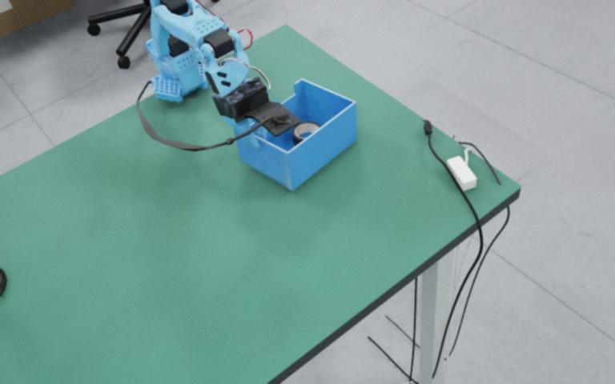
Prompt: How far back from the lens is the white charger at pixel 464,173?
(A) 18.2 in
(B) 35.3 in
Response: B

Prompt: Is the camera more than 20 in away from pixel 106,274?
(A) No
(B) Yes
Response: B

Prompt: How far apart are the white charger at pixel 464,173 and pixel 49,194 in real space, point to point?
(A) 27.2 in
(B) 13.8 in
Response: A

